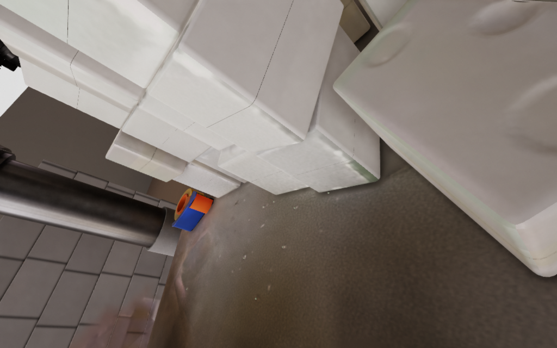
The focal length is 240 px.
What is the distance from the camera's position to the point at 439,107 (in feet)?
0.563

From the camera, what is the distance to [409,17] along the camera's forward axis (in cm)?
23.2

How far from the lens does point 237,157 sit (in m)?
0.398

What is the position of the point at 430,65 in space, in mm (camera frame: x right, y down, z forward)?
(122, -87, 191)

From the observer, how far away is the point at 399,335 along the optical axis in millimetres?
262

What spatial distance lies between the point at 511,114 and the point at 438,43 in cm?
9.2

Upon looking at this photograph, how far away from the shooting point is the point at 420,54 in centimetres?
20.3

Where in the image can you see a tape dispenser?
[193,206]

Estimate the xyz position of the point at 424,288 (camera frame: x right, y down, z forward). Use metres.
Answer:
(0.160, 0.126, 0.263)

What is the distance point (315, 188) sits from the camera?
41.7 cm

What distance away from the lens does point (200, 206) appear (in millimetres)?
731

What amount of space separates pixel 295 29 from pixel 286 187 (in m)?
0.285

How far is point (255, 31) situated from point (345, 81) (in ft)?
0.353

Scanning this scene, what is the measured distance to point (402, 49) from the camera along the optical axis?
0.222 meters

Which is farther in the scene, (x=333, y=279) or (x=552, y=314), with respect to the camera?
(x=333, y=279)

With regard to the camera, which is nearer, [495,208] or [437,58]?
[495,208]

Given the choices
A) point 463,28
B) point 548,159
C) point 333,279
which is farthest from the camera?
point 333,279

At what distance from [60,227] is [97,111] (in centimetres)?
55.4
